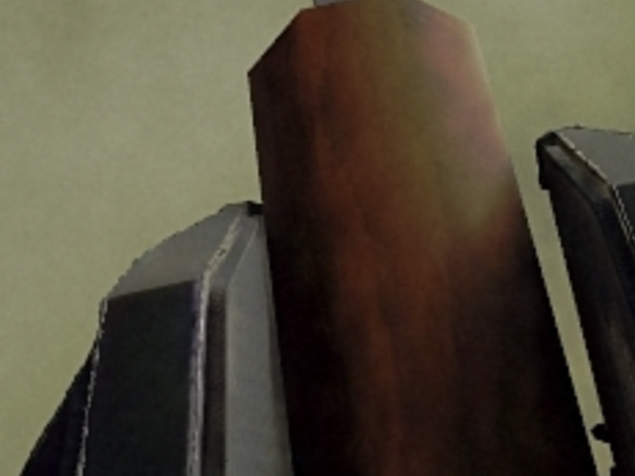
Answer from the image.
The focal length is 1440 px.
At what distance from the camera does the fork near [410, 361] appear? Answer: The depth is 0.096 m.
The surface at [100, 372] nearer to the lens than the surface at [75, 136]? Return a boolean. Answer: true
More than 0.05 m between the camera and the surface at [531, 282]? Return a boolean. Answer: true
